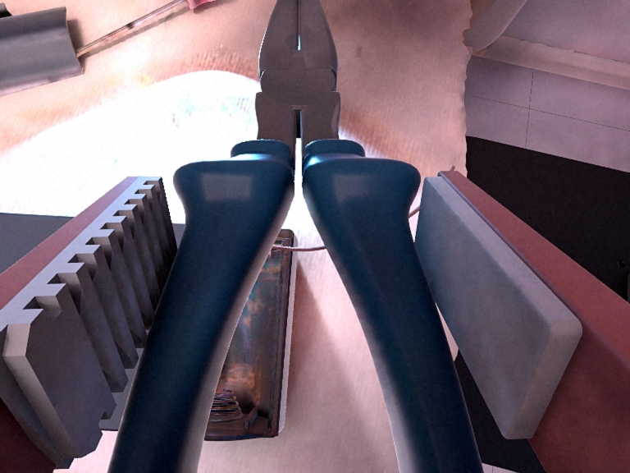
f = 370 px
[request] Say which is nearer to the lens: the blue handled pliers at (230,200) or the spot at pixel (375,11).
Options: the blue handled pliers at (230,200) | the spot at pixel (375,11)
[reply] the blue handled pliers at (230,200)
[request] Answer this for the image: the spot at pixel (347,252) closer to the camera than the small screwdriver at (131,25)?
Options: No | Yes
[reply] Yes
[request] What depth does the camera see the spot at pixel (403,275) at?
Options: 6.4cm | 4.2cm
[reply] 6.4cm
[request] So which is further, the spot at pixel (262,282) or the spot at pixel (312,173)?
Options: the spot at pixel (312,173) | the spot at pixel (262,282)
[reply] the spot at pixel (262,282)
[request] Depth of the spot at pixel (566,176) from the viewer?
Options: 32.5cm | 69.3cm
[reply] 69.3cm
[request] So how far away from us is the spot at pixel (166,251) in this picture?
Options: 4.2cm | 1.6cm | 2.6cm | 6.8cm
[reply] 6.8cm
